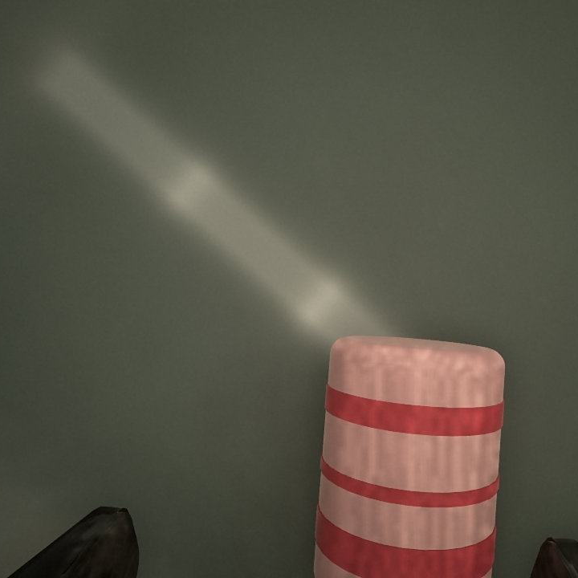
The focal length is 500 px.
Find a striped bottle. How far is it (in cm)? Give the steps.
Pixel: (413, 474)
Edge pixels: (321, 455), (498, 466)
Size in the image = sqrt((498 - 321)^2 + (466 - 455)^2) = 177 px
Physical size ≈ 3.0 cm
Distance from the camera = focal length * physical size / size in the image = 500 * 3.0 / 177 = 8.5 cm
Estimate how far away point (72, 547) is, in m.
0.08
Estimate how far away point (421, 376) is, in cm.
7.8
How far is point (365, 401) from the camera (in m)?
0.08
